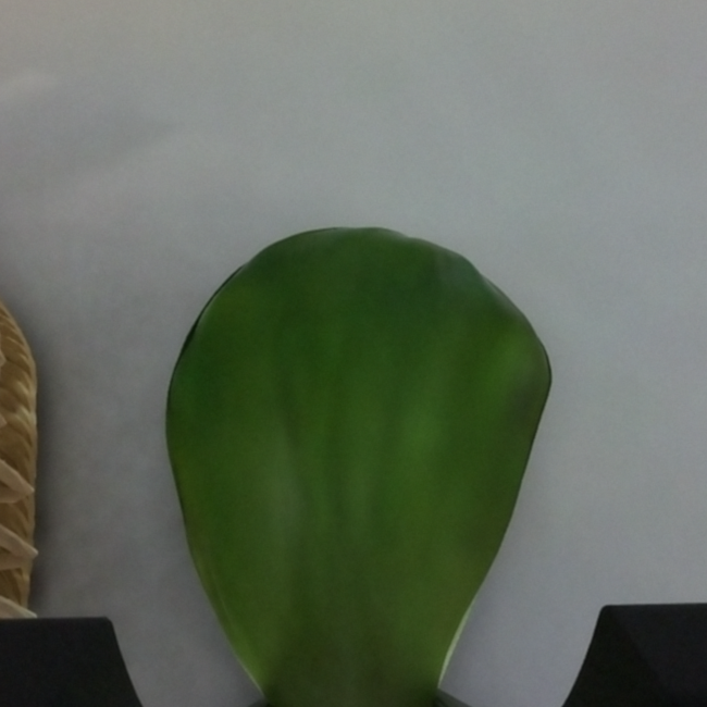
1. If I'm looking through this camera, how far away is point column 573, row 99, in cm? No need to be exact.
30cm.
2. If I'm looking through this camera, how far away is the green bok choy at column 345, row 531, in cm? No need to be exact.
12cm.
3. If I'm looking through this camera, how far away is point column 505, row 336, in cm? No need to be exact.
15cm.
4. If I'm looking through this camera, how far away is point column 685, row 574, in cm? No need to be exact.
17cm.
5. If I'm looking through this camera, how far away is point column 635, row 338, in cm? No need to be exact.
22cm.
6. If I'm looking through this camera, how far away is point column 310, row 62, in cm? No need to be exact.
31cm.
